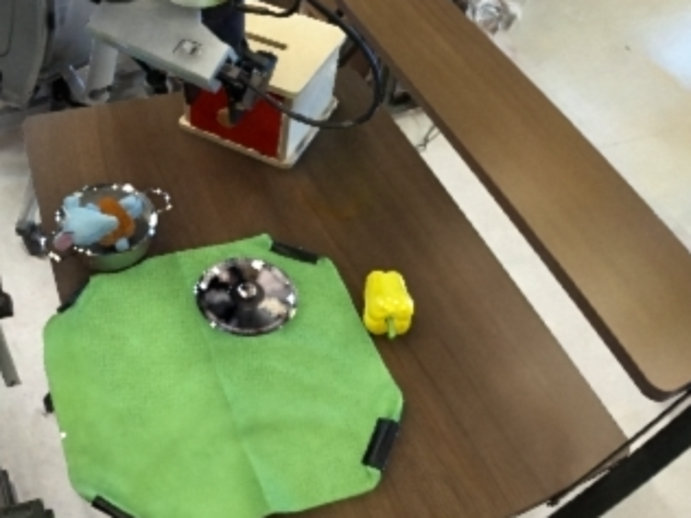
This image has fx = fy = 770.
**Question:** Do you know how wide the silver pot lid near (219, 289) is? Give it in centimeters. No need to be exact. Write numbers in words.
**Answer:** ten centimetres

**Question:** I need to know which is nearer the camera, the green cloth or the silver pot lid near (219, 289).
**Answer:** the green cloth

